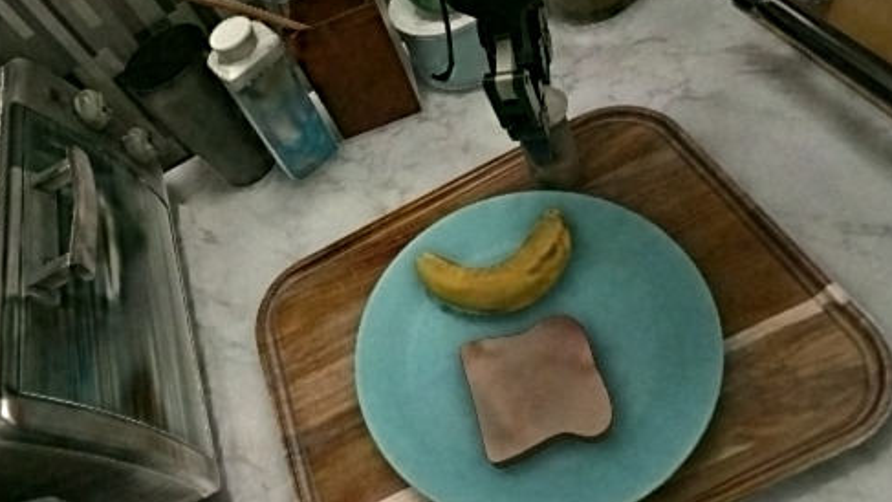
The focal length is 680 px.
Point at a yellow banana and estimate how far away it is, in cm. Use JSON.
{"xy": [530, 264], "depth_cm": 50.2}
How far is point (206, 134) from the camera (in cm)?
66.2
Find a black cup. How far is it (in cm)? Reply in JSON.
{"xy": [184, 85], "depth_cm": 61.5}
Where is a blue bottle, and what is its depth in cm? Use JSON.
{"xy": [277, 112], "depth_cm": 63.8}
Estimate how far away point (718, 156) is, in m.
0.546
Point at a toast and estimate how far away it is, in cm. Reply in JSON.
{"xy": [557, 402], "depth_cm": 45.0}
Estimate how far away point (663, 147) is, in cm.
55.0
